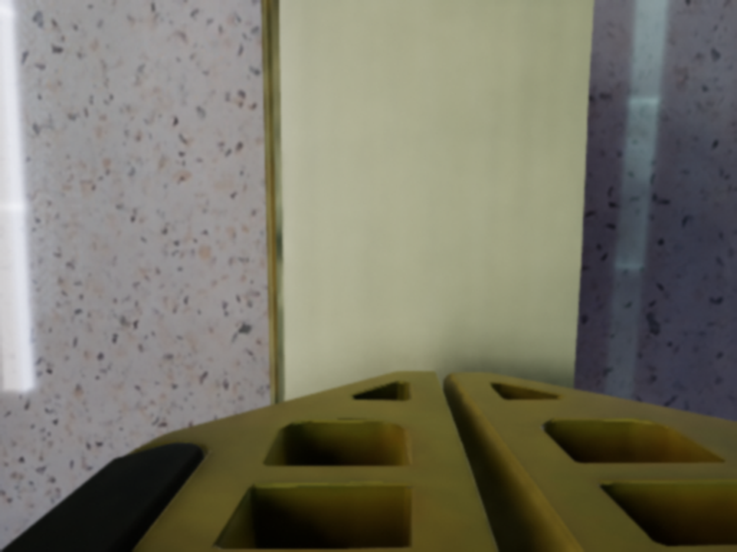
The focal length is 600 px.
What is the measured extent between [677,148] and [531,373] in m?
0.133

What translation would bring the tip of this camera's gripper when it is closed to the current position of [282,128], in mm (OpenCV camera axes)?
(-20, -37, 4)

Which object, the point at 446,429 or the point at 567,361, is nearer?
the point at 446,429

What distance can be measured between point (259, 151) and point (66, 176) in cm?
6.0

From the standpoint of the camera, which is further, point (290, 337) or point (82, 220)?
point (82, 220)

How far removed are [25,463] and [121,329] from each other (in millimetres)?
57

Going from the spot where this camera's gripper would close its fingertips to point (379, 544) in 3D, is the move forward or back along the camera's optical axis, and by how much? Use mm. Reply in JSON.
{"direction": "back", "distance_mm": 35}

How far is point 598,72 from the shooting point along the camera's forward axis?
177mm

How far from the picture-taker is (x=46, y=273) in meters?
0.188

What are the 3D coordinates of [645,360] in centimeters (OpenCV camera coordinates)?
(8.8, 2.7, 18.9)

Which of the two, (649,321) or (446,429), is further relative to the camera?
(649,321)

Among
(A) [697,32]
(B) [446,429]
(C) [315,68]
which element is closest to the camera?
(B) [446,429]

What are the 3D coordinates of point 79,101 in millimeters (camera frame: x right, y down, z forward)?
(-87, -53, 180)

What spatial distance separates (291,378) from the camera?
8.5cm

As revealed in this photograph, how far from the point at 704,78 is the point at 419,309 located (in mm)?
148

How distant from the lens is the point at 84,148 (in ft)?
0.598

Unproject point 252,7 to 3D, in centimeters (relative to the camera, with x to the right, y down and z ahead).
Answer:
(-3.4, -7.9, 17.6)

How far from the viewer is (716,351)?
188 millimetres

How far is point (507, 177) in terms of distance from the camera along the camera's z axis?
77mm

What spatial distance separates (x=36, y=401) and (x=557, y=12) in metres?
0.192

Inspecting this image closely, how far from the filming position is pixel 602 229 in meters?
0.184

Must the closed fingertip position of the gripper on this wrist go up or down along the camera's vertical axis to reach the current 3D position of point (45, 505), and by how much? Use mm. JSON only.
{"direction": "down", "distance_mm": 59}

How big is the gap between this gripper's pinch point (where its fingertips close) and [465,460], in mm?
33

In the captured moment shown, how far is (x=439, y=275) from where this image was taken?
0.080 m

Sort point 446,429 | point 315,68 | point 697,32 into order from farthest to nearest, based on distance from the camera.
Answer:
point 697,32
point 315,68
point 446,429

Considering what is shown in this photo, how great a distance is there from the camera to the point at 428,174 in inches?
3.09
